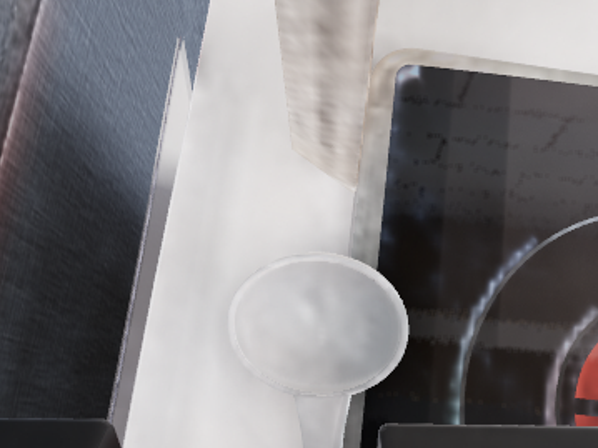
> Along the viewing direction, how far away is pixel (x=385, y=134), in centimeters? A rough figure will do. Number only.
20
> what depth is pixel (x=302, y=358) at
(in centimeters) A rough figure will do. Number only.
17
> What's the depth of the grey ladle at (x=332, y=315) in this frame, in centimeters? A rough figure will do. Number only.
17
> 10 centimetres — is pixel (x=242, y=137) closer than that to the camera? Return a boolean.
false
